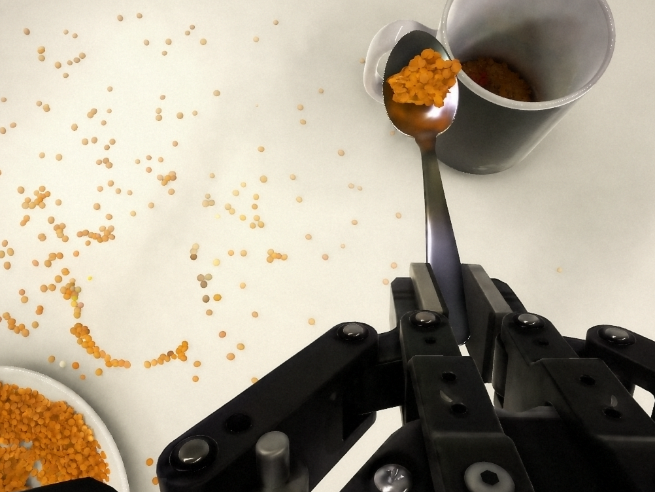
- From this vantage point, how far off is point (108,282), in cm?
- 33.0 cm
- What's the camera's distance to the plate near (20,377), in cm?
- 30.1 cm
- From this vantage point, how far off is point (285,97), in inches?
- 13.9 in
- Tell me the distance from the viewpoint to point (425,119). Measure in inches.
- 8.1 in
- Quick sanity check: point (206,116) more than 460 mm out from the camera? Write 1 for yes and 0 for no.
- 0
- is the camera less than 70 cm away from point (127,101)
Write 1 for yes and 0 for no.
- 1
